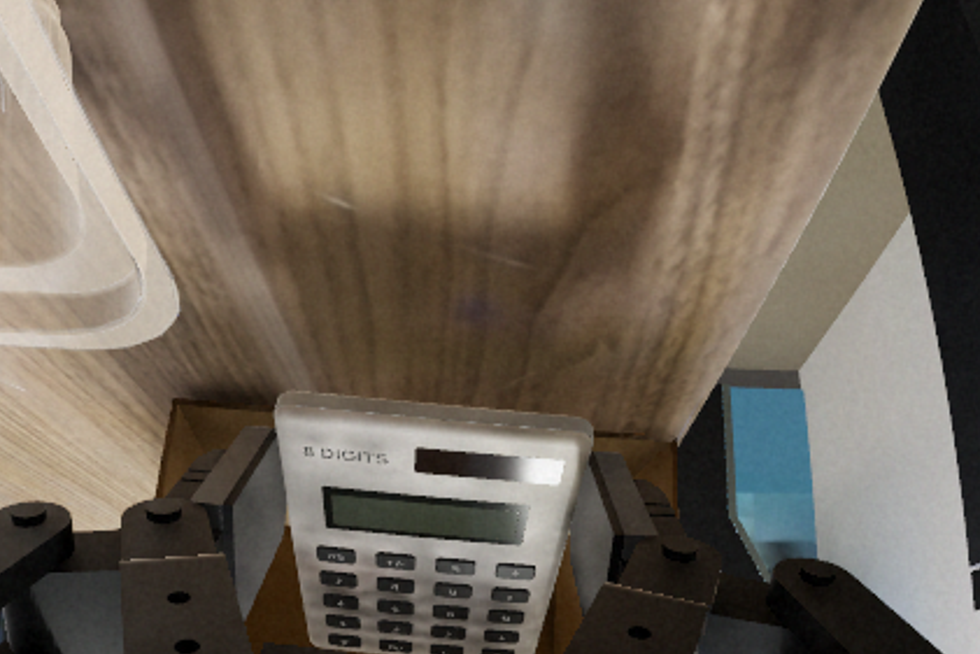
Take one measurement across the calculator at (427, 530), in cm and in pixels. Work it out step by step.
Physical span ≈ 5.4 cm
Endpoints: (289, 518), (565, 543)
Span in the image = √((565 − 289)² + (543 − 518)²) = 277 px
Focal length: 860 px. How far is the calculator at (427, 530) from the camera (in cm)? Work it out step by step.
Depth = focal length × physical span ÷ span in the image = 860 × 5.4 ÷ 277 = 16.8 cm
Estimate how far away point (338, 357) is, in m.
0.214
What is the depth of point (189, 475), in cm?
13.5
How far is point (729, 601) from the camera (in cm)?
10.9
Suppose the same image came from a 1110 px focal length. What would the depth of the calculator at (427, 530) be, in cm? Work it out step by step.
Depth = focal length × physical span ÷ span in the image = 1110 × 5.4 ÷ 277 = 21.6 cm
